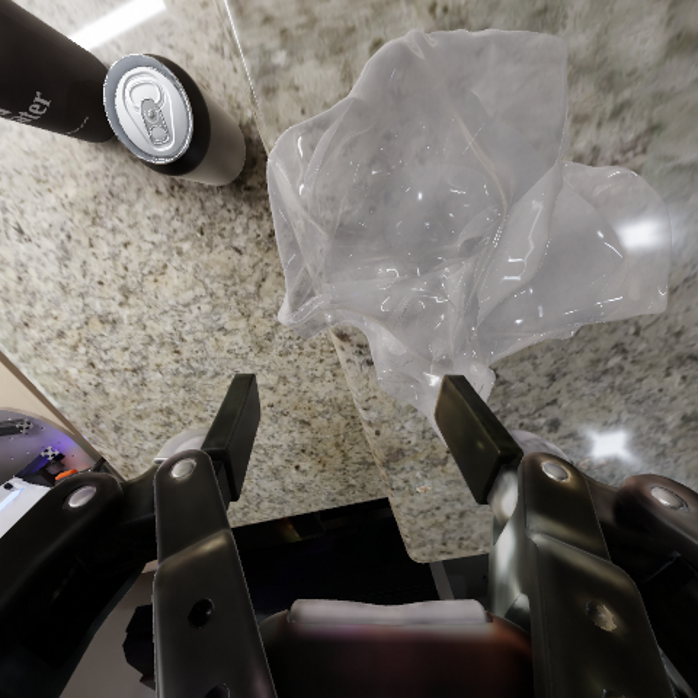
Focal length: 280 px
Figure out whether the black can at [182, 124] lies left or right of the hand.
left
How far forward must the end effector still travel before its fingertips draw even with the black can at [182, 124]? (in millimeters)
135 millimeters
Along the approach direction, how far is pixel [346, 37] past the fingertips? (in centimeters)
13.6 centimeters
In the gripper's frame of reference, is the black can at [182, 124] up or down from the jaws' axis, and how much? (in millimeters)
111 millimeters up
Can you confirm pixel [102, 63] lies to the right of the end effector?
no
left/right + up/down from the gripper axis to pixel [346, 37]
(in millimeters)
5 millimeters right; 152 millimeters up
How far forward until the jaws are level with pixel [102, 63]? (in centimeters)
25.7 centimeters
